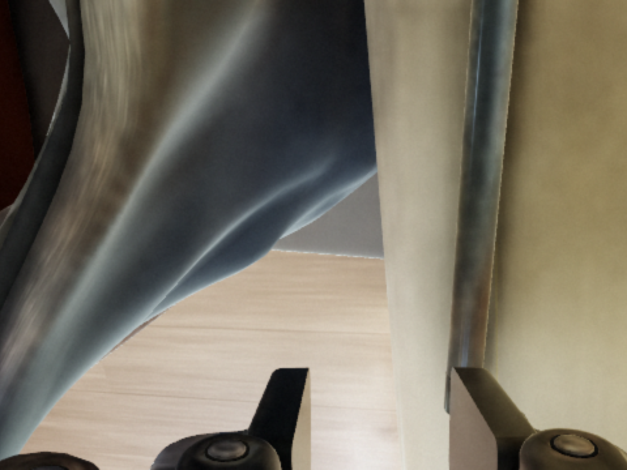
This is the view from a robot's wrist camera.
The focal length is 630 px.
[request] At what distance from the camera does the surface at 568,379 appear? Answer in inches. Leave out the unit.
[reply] 5.2
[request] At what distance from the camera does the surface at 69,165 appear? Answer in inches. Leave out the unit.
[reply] 2.6
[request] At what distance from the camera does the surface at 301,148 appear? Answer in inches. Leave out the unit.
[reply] 7.8
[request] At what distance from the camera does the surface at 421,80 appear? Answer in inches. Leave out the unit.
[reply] 4.7
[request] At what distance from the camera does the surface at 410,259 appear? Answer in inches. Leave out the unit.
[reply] 5.4
